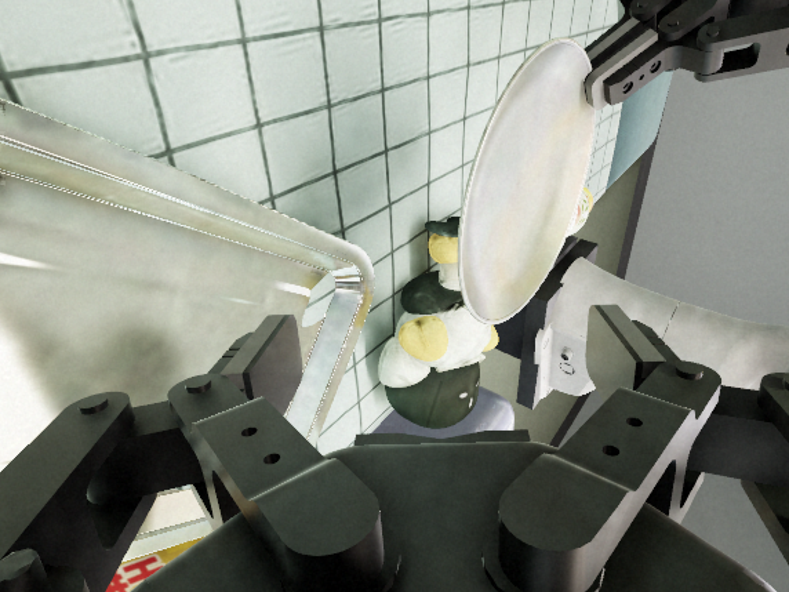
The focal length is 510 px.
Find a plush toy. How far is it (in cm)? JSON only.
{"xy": [433, 302], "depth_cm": 36.9}
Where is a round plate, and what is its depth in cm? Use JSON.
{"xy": [531, 224], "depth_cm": 27.8}
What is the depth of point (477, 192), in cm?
21.5
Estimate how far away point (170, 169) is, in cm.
19.6
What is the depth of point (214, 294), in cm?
25.1
